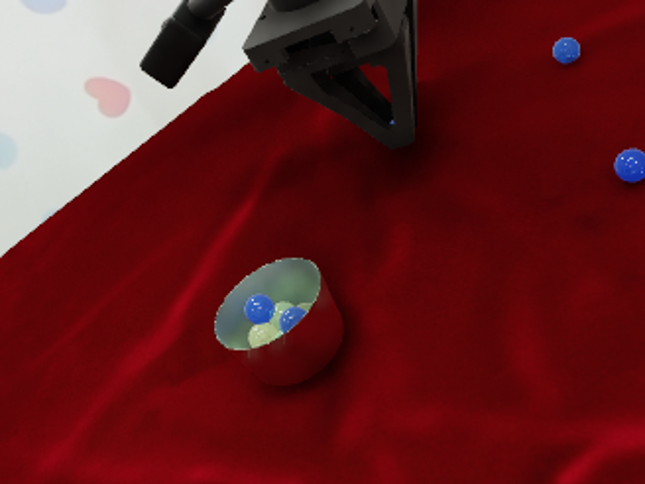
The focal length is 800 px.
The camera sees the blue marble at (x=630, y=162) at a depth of thirty-three centimetres.
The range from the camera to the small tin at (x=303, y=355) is thirty-three centimetres.
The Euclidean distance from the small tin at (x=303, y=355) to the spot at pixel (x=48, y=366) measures twenty centimetres.
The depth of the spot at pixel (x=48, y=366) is forty-six centimetres.
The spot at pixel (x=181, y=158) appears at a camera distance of fifty-nine centimetres.
